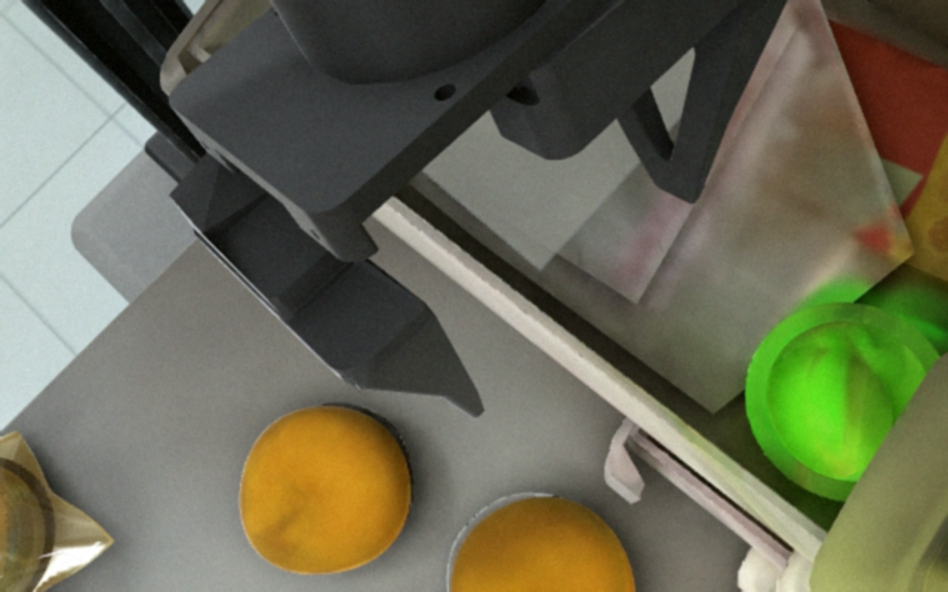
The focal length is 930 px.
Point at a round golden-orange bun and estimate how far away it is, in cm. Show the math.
Location: (316, 502)
Edge pixels: (239, 488), (414, 488)
Apparent size = 414 - 239 = 175 px
Actual size ≈ 8.7 cm
Distance = focal length · actual size / apparent size = 930 · 8.7 / 175 = 46.2 cm
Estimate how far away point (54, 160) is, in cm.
143.3
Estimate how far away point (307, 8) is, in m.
0.155
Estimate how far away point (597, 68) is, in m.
0.169
